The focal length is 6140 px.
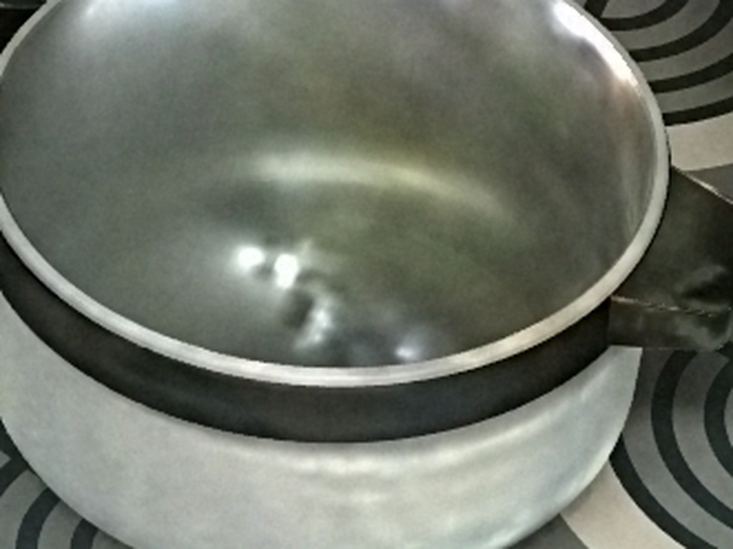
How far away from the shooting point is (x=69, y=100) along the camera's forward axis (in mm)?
1115

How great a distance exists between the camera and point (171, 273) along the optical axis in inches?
44.61

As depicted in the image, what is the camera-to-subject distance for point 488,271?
3.733 feet

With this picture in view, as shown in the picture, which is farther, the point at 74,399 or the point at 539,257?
the point at 539,257

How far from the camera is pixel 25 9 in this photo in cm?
110.2

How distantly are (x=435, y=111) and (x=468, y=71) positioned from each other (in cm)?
1.3

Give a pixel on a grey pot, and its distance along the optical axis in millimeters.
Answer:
(235,200), 1148 millimeters

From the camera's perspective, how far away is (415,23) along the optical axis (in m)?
1.129

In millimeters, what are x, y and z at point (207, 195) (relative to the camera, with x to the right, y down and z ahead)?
(-30, -15, 1147)

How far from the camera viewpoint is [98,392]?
3.452ft

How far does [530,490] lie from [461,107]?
9.6 centimetres

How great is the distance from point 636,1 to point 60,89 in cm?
14.3

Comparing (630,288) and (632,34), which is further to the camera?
(632,34)

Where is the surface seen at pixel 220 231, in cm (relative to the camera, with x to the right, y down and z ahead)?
(-2.7, -0.8, 114.2)

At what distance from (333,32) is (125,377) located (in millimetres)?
114

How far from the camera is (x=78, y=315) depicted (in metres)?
1.043

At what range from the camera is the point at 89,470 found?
1.068 meters
